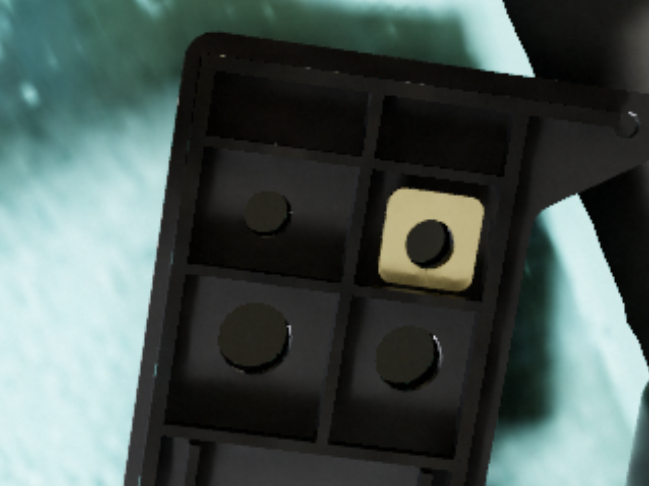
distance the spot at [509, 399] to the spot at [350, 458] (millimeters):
14
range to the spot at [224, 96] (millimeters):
105
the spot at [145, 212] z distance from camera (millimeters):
108
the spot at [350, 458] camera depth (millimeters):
108
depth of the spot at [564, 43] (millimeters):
113
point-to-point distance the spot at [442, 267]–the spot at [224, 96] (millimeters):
19
